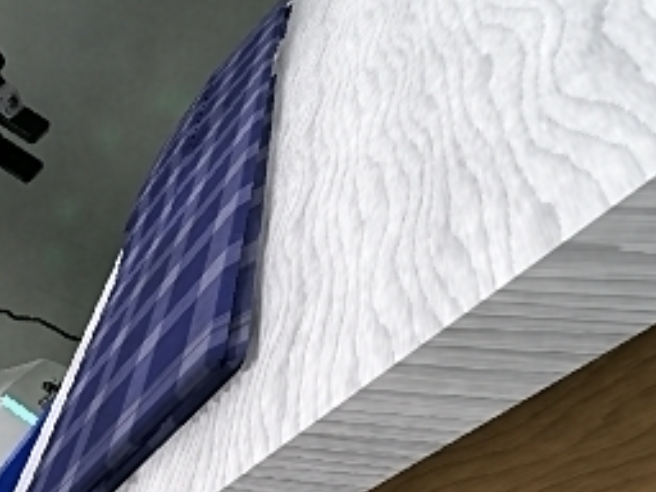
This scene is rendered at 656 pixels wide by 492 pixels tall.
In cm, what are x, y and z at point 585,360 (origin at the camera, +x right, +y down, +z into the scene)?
(3.5, 1.8, 12.4)

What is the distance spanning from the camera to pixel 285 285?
0.616 feet

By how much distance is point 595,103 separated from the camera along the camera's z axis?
5.02 inches

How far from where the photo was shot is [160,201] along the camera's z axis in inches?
16.50

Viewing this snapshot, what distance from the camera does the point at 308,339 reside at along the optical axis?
0.156 meters

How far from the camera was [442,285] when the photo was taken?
0.421ft

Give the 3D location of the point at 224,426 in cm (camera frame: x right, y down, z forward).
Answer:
(-2.7, 4.4, 16.4)

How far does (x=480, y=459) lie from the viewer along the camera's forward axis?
16.5 centimetres

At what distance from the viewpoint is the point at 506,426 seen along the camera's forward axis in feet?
0.523

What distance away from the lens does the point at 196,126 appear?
0.452 metres

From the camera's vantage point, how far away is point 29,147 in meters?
0.720
